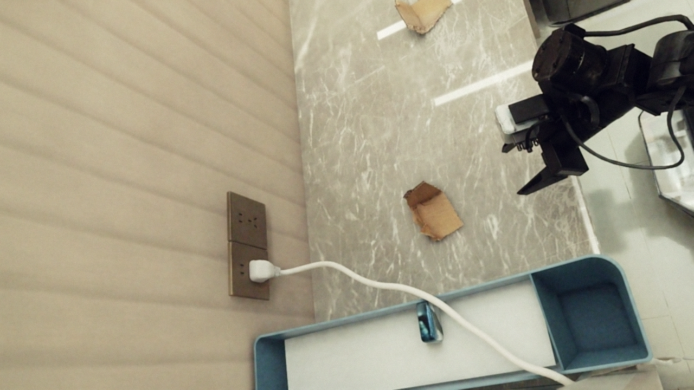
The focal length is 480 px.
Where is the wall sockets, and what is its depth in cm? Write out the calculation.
Pixel: (247, 234)
Edges: (246, 197), (249, 298)
Apparent size = √((249 − 246)² + (298 − 197)²) = 101 px
Real size ≈ 17.2 cm
Distance = focal length × real size ÷ apparent size = 480 × 17.2 ÷ 101 = 81.7 cm
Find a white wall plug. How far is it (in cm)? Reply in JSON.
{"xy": [262, 269], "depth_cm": 77.5}
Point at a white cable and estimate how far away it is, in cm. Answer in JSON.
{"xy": [415, 292], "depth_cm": 62.5}
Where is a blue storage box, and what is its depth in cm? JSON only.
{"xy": [578, 308], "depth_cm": 68.5}
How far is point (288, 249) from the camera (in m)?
0.906
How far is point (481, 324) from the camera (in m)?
0.610
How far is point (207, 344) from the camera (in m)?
0.676
